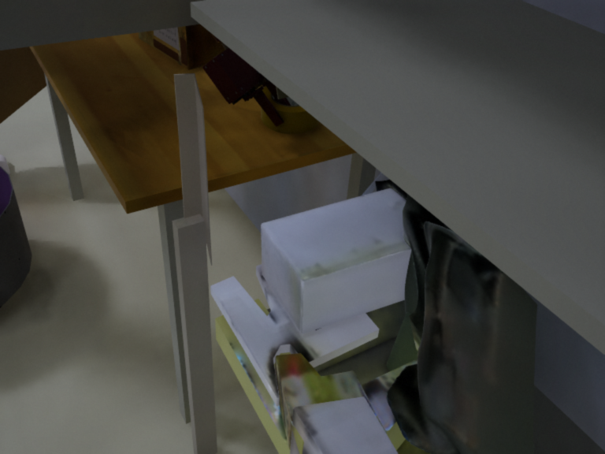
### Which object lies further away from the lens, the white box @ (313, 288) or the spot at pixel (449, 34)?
the white box @ (313, 288)

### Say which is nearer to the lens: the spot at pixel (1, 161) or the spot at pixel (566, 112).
the spot at pixel (566, 112)

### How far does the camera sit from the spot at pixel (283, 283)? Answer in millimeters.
1045 millimeters

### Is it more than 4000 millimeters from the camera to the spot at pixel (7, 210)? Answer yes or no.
no

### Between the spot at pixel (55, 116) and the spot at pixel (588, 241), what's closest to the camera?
the spot at pixel (588, 241)

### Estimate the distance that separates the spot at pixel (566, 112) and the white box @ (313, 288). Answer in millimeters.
481 millimeters

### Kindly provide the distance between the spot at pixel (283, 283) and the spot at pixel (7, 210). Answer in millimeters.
1003 millimeters

